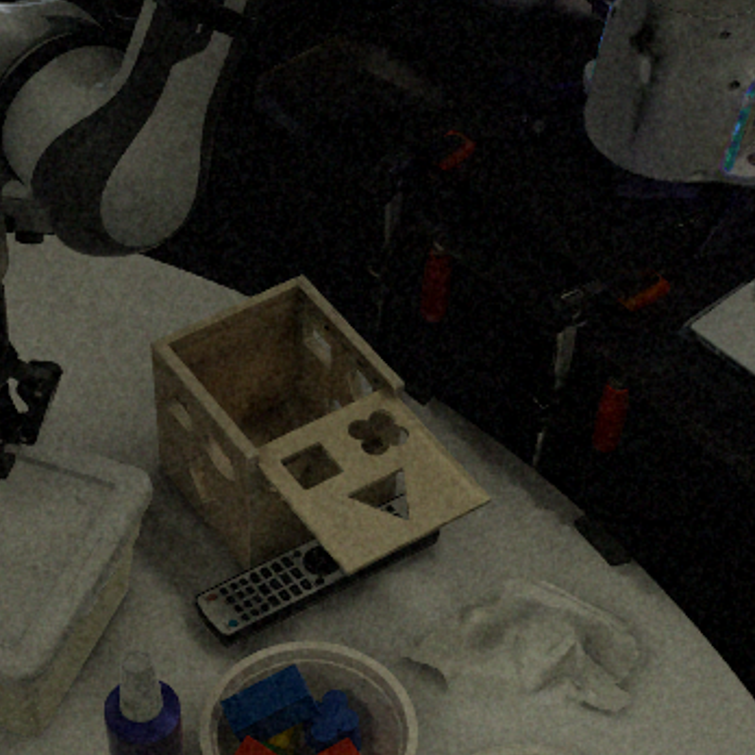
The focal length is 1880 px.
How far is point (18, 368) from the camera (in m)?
1.230
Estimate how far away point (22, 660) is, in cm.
127.7
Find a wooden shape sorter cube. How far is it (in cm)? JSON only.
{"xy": [220, 423], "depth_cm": 138.1}
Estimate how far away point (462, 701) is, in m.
1.412
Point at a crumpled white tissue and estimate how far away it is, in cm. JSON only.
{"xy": [512, 649], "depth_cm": 142.3}
